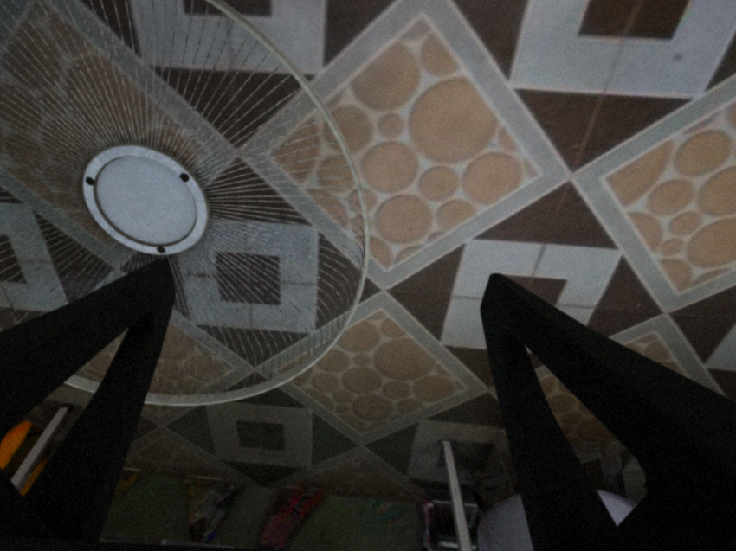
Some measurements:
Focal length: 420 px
- how much do we shift the wrist sideways to center the fingers on the spot at (x=28, y=48)
Answer in millimeters. Just the number. Positive means right.
= -248
- how much do we shift the wrist sideways to center the fingers on the spot at (x=138, y=169)
Answer in millimeters. Just the number. Count right as positive.
= -188
- how much do we shift the wrist sideways to center the fingers on the spot at (x=177, y=202)
Answer in millimeters. Just the number. Count right as positive.
= -156
